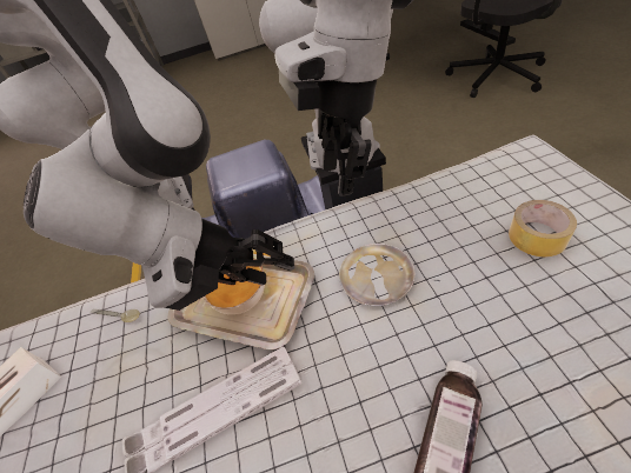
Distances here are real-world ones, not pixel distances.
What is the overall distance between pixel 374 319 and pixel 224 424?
286 millimetres

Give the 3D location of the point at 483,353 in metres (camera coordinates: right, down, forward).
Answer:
(0.256, 0.178, 0.558)

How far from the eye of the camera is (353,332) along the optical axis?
2.015 ft

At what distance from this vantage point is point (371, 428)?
1.692 feet

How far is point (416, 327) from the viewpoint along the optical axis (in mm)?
603

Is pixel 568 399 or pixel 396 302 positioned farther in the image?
pixel 396 302

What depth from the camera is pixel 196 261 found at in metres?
0.46

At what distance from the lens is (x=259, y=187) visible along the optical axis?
90.2cm

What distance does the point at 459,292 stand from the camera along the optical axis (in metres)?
0.63

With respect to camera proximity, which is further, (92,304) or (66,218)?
(92,304)

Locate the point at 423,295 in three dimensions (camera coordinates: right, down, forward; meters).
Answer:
(0.190, 0.104, 0.640)

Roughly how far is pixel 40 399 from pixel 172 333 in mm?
240

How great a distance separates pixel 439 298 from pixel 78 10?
618 mm

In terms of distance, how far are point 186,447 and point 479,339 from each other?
0.47 m

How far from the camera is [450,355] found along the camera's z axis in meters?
0.56

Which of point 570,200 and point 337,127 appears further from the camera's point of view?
point 570,200

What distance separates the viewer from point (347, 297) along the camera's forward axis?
66.3 cm

